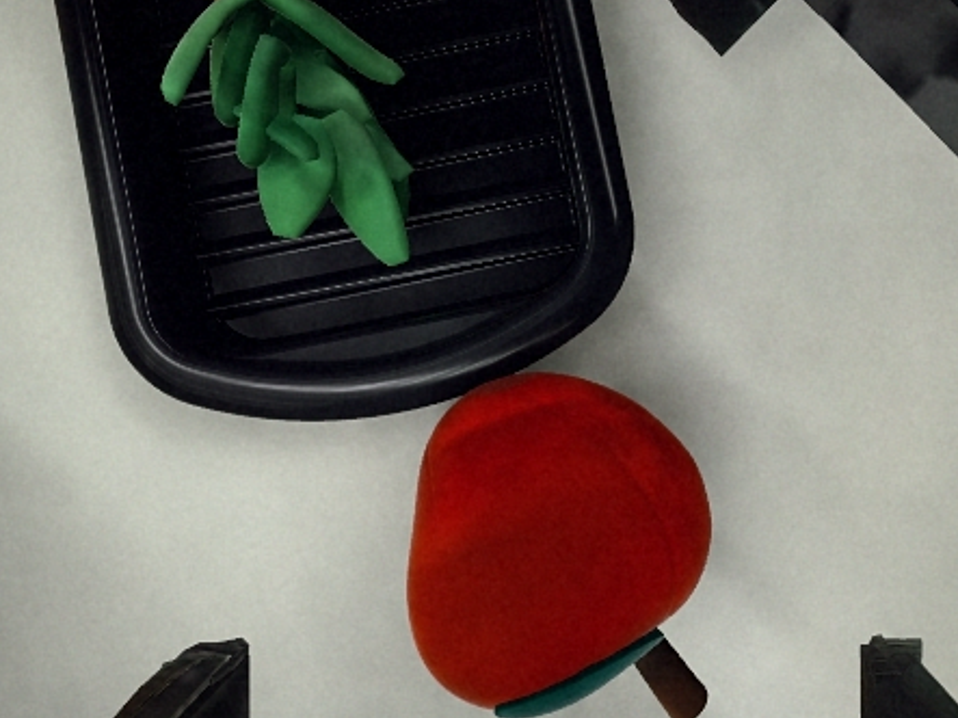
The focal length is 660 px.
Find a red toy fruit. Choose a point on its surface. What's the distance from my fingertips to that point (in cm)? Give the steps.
Where the fingertips would meet: pixel (557, 672), depth: about 10.3 cm
Red toy fruit: pixel (543, 498), depth: about 14.6 cm
Forward = object depth - fingertip depth = 14.6 - 10.3 = 4.3 cm
Right of the fingertips: about -0.4 cm
Down from the fingertips: about -1.2 cm
Straight-line distance = sqrt(forward^2 + right^2 + down^2) = sqrt(4.3^2 + (-0.4)^2 + (-1.2)^2) = 4.5 cm
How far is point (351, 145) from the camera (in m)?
0.181
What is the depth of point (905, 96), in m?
0.999
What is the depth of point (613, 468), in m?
0.152
